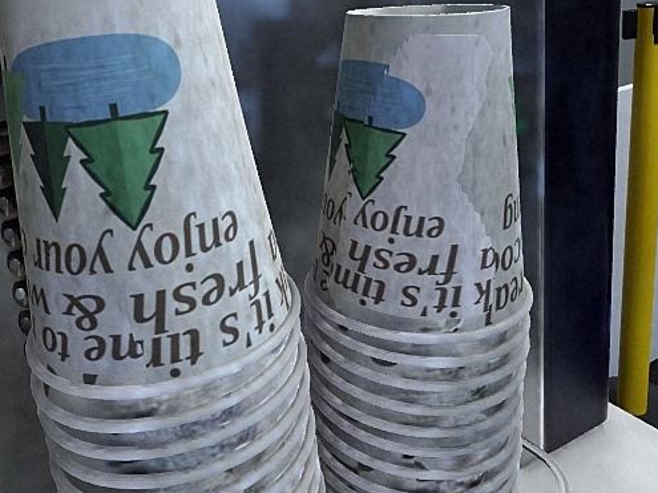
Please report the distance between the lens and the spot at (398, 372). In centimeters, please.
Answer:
26.5 cm.
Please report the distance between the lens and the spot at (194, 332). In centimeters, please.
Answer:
19.1 cm.
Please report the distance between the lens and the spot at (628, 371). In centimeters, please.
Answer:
177.4 cm.
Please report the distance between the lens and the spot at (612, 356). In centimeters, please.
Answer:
196.8 cm.
